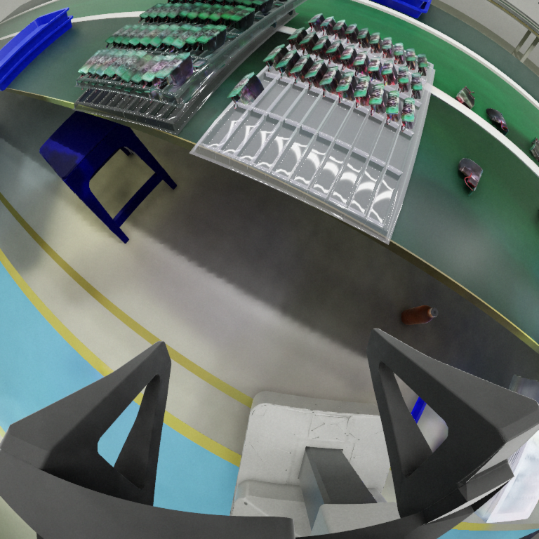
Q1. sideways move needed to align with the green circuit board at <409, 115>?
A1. right by 240 mm

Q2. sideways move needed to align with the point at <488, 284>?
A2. right by 362 mm

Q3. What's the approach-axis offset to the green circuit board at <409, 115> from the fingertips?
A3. 347 mm

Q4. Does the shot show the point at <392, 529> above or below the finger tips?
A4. below

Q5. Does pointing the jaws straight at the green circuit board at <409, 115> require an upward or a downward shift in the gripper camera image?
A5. up

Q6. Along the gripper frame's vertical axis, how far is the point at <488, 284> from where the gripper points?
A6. down by 100 mm

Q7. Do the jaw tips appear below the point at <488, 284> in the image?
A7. yes

